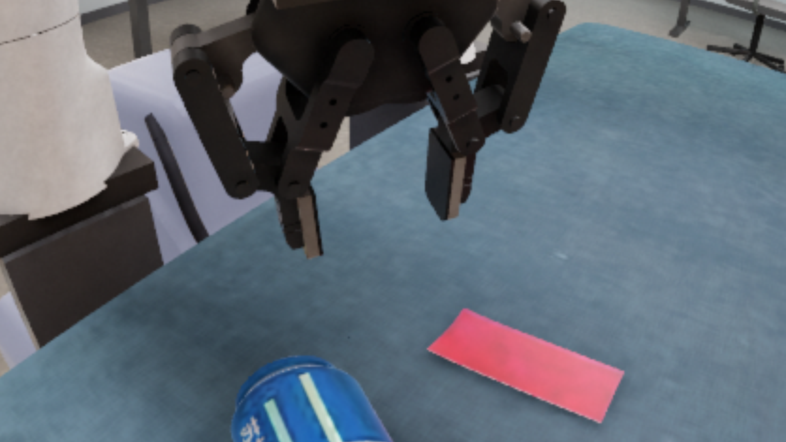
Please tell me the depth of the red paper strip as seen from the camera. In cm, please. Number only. 33.1
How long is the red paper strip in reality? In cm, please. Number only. 10.8
